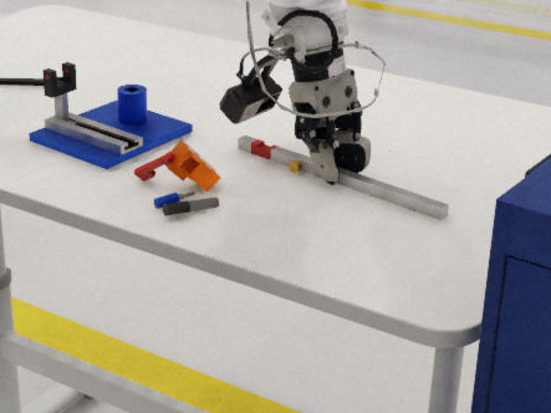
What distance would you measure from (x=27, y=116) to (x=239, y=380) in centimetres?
87.9

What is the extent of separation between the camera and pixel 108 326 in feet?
7.41

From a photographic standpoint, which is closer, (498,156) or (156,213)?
(156,213)

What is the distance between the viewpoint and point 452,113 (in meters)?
1.43

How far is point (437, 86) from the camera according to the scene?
5.000ft

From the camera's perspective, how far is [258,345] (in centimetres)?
220.8

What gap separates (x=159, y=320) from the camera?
228.4 cm

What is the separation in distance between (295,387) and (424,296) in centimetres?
110.8

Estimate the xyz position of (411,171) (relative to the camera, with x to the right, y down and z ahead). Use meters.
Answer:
(0.155, -0.041, 1.263)

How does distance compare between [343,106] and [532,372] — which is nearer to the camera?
[532,372]

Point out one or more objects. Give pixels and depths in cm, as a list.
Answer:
- orange block (184, 167): 118.5 cm
- rod (16, 81): 147.5 cm
- black u-shaped bracket (61, 98): 130.1 cm
- column (389, 190): 117.9 cm

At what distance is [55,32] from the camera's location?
1701 millimetres

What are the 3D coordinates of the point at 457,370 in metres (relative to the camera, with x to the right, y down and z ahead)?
(0.217, 0.196, 1.323)

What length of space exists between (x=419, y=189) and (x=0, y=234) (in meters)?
0.77

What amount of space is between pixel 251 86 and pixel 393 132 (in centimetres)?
22.3

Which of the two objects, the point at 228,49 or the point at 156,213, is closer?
the point at 156,213

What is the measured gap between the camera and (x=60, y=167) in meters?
1.24

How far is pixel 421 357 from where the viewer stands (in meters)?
2.18
